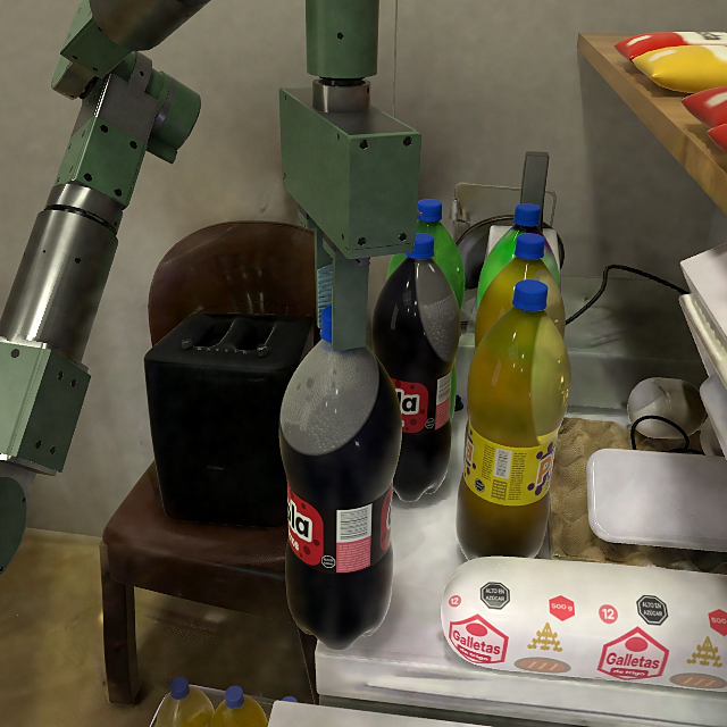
Query: What depth would a depth sensor at the camera report for pixel [493, 409] (millimeters)?
Result: 683 mm
Query: How much distance separates the camera from the white cylindrical package near [491, 593] (millimeters)?
Result: 665 mm
Query: Work out whether the dark cola bottle near [340, 393] or pixel [255, 333] is the more distant one.
Result: pixel [255, 333]
Query: How far away does the yellow soda bottle near [531, 353] sit from the point where this was shot (millimeters)?
Result: 658 mm
Query: Of pixel [348, 507] and the brown chair near [136, 540], which is a longer way from the camera?
Result: the brown chair near [136, 540]
Query: Is pixel [242, 257] more remote from the camera than pixel [543, 650]?
Result: yes
